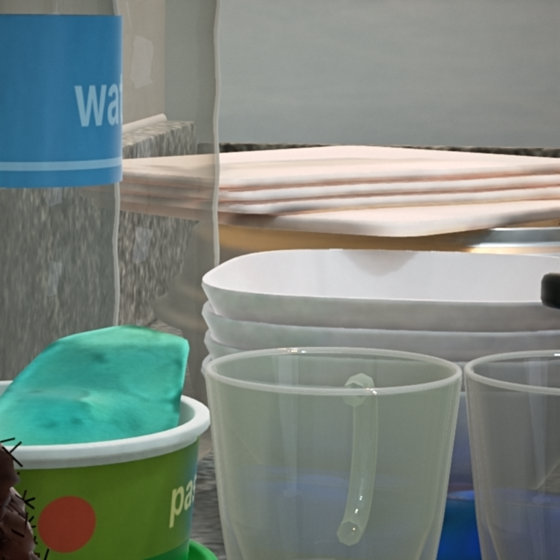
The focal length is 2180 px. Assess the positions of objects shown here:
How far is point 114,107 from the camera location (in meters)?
0.78

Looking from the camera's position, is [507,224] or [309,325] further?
[507,224]

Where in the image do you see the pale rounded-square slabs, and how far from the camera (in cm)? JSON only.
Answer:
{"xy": [280, 171], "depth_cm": 95.0}

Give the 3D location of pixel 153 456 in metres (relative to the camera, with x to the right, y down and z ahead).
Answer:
(-0.039, 0.055, 0.675)

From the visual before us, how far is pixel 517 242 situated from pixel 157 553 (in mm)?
299

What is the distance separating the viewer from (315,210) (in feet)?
3.07

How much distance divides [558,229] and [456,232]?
46mm

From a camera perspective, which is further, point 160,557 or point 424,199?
point 424,199

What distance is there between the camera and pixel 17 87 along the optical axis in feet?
2.48

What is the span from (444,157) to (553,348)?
0.977 ft

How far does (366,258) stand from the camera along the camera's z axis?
2.955 feet

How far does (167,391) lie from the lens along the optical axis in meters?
0.73

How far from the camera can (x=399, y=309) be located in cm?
75.3

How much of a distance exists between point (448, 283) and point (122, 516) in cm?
26.1

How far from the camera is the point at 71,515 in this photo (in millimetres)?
662

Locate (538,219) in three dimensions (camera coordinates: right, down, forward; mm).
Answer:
(112, -26, 947)

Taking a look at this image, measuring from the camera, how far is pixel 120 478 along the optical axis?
2.189 ft

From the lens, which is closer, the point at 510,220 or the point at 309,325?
the point at 309,325
